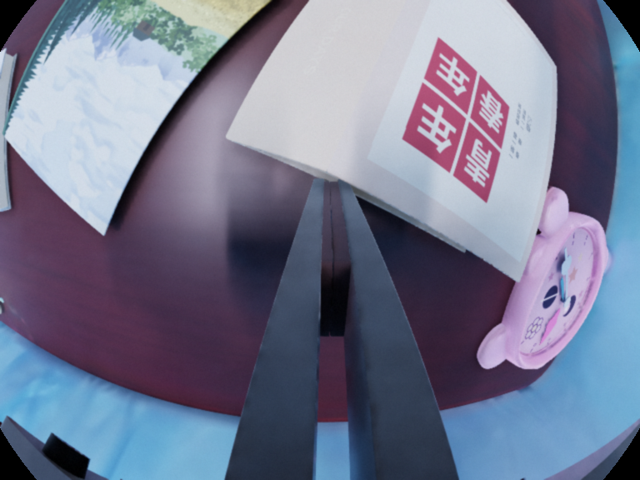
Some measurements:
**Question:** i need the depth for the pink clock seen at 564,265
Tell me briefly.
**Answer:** 15.3 cm.

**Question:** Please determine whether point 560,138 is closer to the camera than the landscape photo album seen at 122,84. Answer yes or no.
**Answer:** No

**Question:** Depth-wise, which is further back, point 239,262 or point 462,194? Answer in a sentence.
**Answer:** Point 239,262 is further.

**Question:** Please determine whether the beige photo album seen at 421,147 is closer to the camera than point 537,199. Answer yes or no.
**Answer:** Yes

